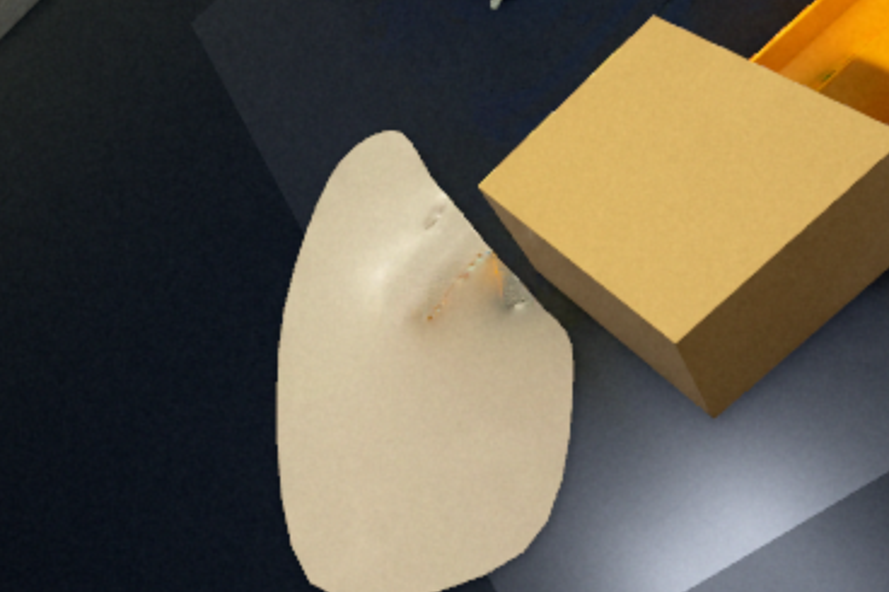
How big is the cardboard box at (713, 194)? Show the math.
Actual span ~ 36.8 cm
Edges: (595, 72), (832, 316)
Span in the image = sqrt((832 - 595)**2 + (316 - 72)**2) = 340 px
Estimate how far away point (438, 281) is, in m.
1.218
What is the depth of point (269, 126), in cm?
158.4
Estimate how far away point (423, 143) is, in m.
1.355
